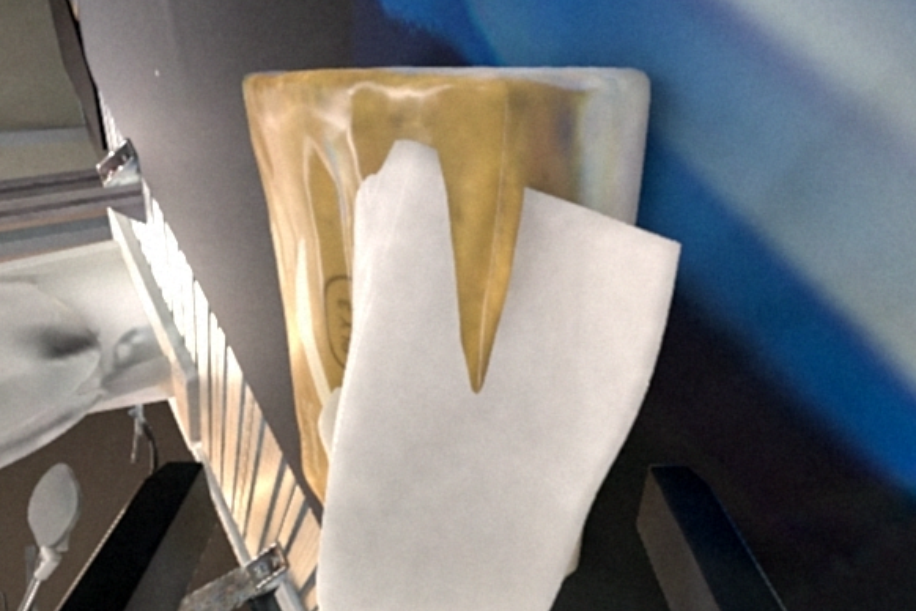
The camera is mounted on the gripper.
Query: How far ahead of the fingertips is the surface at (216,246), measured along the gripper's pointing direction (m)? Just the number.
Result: 0.295
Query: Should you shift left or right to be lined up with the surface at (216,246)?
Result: left
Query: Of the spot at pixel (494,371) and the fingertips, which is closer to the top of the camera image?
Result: the spot at pixel (494,371)
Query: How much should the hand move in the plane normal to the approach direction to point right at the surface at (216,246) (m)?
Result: left 0.162 / down 0.049
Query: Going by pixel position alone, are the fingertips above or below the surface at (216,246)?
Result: below
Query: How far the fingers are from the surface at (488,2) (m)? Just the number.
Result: 0.115
